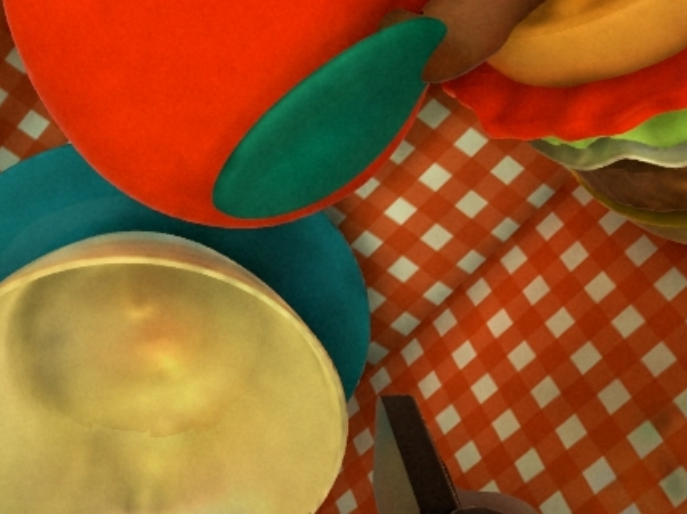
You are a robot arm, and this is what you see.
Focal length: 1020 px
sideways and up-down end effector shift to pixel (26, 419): left: 2.6 centimetres, then down: 1.4 centimetres
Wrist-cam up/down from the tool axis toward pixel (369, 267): up
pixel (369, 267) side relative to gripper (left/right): right
